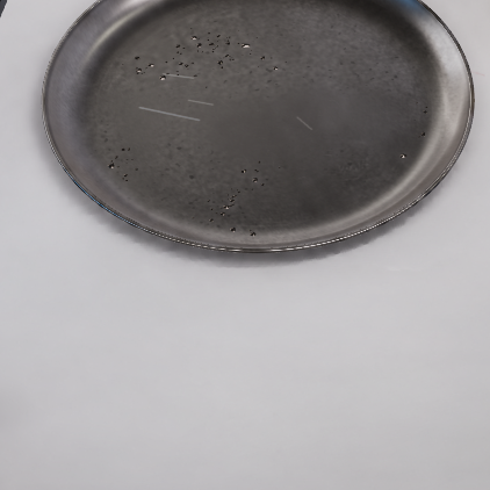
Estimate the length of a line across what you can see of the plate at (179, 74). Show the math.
True size: about 26.6 cm
Opposite edges: (41, 101), (474, 101)
Size in pixels = 474 - 41 = 433 px
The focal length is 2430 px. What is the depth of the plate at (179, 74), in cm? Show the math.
Depth = focal length * true size / size in pixels = 2430 * 26.6 / 433 = 149.3 cm
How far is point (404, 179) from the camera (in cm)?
145.1
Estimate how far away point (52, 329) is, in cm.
138.0
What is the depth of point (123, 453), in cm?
131.6
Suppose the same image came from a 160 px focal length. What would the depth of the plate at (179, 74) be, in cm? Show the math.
Depth = focal length * true size / size in pixels = 160 * 26.6 / 433 = 9.8 cm
